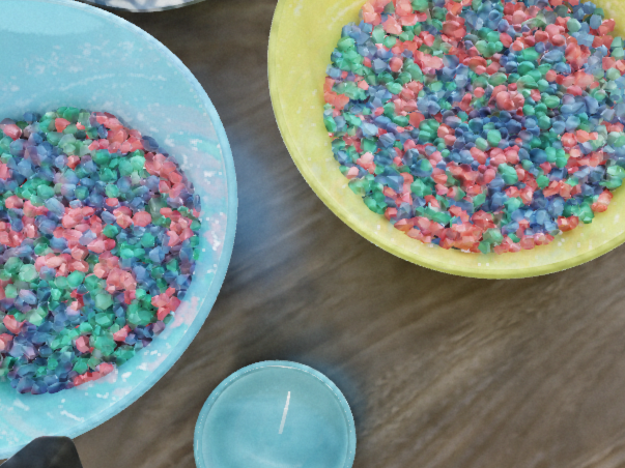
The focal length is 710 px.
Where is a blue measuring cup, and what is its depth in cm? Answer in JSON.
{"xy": [266, 435], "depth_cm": 30.6}
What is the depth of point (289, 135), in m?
0.267
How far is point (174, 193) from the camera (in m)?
0.307
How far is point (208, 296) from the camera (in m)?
0.253
